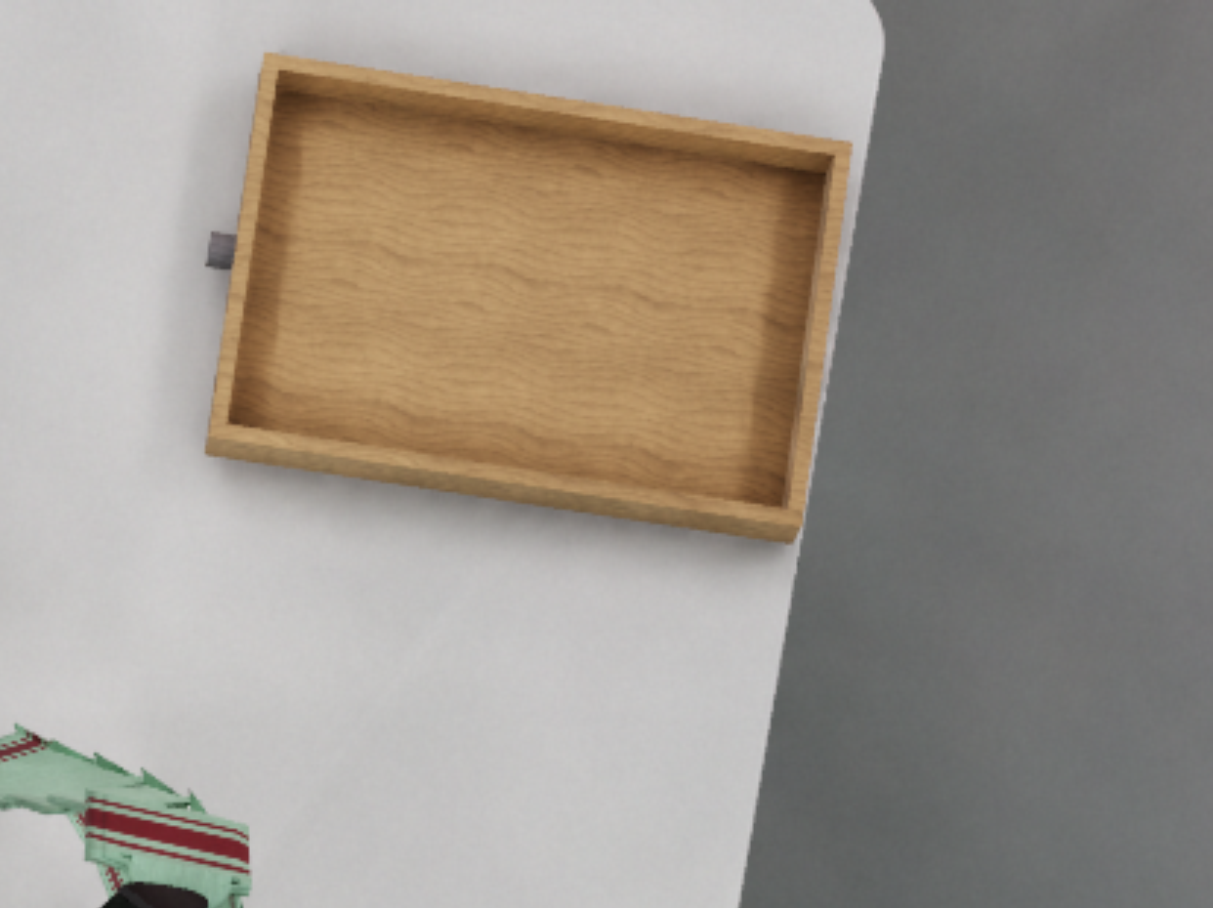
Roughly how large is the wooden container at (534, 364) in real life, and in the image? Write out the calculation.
Physical size: about 31.3 cm
Edges: (208, 249), (825, 343)
Apparent size = sqrt((825 - 208)^2 + (343 - 249)^2) = 624 px
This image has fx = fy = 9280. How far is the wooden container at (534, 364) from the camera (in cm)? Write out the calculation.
Distance = focal length * physical size / apparent size = 9280 * 31.3 / 624 = 465.5 cm
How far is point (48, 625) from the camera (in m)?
4.610
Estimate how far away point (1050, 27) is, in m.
5.536
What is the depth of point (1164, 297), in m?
5.511
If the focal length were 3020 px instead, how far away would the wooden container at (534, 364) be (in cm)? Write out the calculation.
Distance = focal length * physical size / apparent size = 3020 * 31.3 / 624 = 151.5 cm
